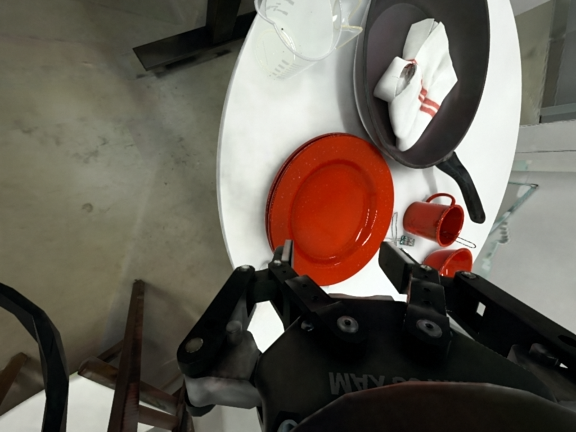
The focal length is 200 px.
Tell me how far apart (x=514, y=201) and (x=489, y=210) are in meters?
0.819

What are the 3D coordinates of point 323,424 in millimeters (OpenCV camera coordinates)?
(6, 35, 33)

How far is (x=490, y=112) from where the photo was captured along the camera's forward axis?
1.690ft

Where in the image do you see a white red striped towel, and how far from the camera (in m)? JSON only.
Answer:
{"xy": [416, 104], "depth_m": 0.354}

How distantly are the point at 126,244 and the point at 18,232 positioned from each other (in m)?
0.313

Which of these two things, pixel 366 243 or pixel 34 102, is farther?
pixel 34 102

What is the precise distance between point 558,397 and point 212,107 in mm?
1060

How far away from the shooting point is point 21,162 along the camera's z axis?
671mm

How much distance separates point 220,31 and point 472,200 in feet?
3.073

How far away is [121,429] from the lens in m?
0.458

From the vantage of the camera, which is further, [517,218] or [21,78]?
[517,218]

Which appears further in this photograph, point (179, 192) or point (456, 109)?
point (179, 192)

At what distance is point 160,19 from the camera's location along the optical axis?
738 millimetres

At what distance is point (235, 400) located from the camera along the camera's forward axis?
0.064 m

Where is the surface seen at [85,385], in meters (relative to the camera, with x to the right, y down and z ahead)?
(-0.555, 0.464, 0.539)

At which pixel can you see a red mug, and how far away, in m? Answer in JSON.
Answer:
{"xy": [437, 218], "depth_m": 0.393}

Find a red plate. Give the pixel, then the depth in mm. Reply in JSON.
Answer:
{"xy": [351, 203], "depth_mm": 363}

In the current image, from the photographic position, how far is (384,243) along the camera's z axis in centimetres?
14.7

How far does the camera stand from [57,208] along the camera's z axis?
0.735 m

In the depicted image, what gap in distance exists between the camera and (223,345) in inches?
3.17
